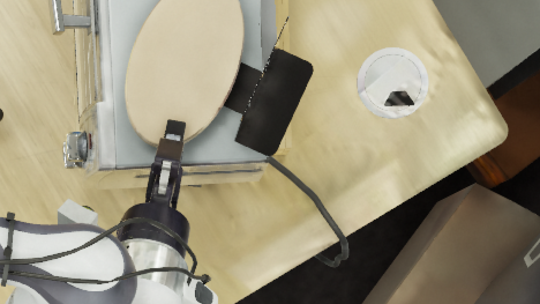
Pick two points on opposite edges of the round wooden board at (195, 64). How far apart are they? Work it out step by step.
Real size ~ 12.1 cm
Endpoints: (133, 44), (235, 78)
Size in pixels = sqrt((235 - 133)**2 + (78 - 44)**2) = 108 px
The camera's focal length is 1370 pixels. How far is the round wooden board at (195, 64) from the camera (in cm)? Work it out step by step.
Depth = focal length * real size / size in pixels = 1370 * 12.1 / 108 = 153.5 cm
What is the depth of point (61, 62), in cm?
183.4
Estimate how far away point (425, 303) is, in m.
2.431
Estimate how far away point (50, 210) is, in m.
1.833
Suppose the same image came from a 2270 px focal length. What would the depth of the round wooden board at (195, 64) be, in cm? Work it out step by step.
Depth = focal length * real size / size in pixels = 2270 * 12.1 / 108 = 254.3 cm
